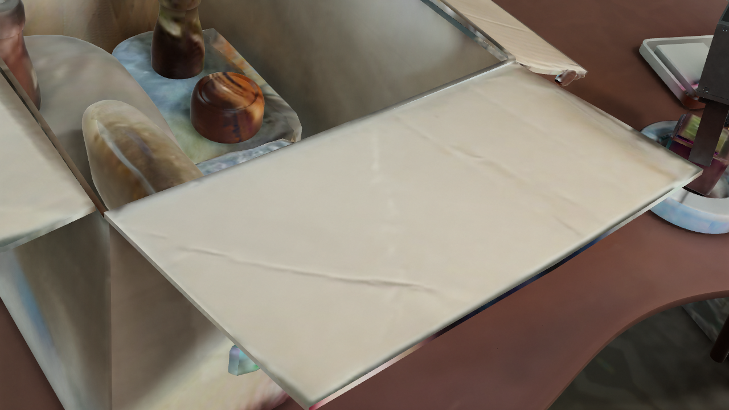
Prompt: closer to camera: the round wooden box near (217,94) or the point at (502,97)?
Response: point at (502,97)

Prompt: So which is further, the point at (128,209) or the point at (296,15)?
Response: point at (296,15)

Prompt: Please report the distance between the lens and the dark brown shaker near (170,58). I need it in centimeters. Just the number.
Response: 84

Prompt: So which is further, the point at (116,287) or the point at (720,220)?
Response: point at (720,220)

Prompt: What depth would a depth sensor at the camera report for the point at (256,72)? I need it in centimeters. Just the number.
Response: 90

